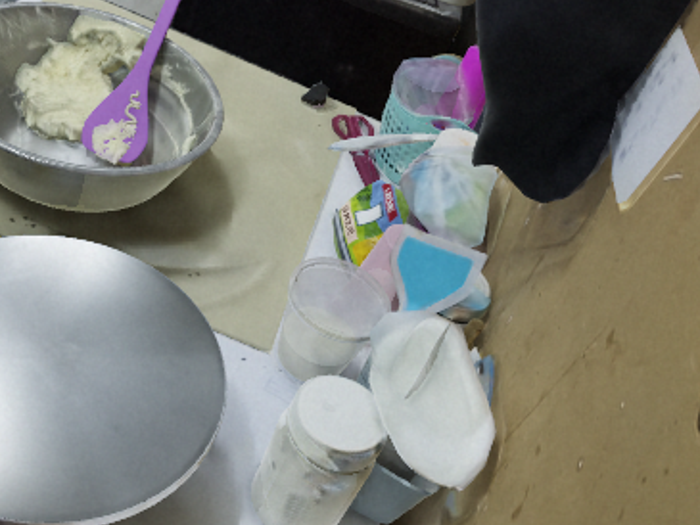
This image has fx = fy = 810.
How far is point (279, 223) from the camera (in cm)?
110.6
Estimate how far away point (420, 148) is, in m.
1.199
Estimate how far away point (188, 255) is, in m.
1.007
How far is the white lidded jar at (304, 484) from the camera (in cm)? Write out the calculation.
Actual span ≈ 9.0 cm
Edges: (262, 459), (346, 510)
Apparent span = √((346 − 262)² + (510 − 459)²) = 98 px
Depth = focal length × actual span ÷ apparent span = 810 × 9.0 ÷ 98 = 74.4 cm
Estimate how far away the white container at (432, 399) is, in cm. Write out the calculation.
Actual span ≈ 16.5 cm
Edges: (426, 310), (439, 486)
Apparent span = √((439 − 426)² + (486 − 310)²) = 176 px
Depth = focal length × actual span ÷ apparent span = 810 × 16.5 ÷ 176 = 75.9 cm
